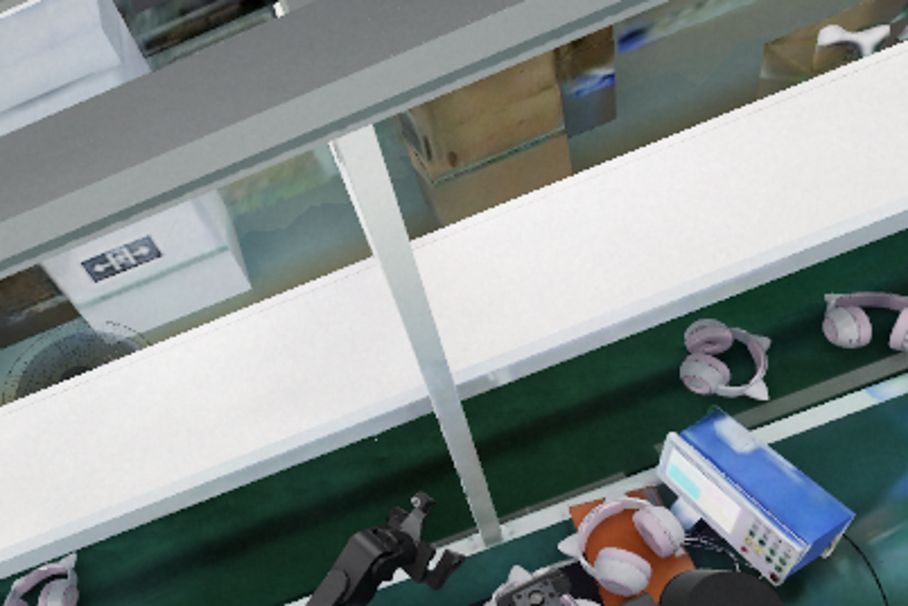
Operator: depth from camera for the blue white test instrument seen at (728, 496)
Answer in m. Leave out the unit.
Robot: 1.20
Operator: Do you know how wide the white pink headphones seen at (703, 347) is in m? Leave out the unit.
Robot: 0.17
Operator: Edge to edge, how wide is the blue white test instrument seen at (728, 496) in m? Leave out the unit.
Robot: 0.18
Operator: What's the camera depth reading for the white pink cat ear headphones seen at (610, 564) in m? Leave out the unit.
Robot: 1.25
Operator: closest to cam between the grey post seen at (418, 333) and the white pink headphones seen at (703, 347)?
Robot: grey post
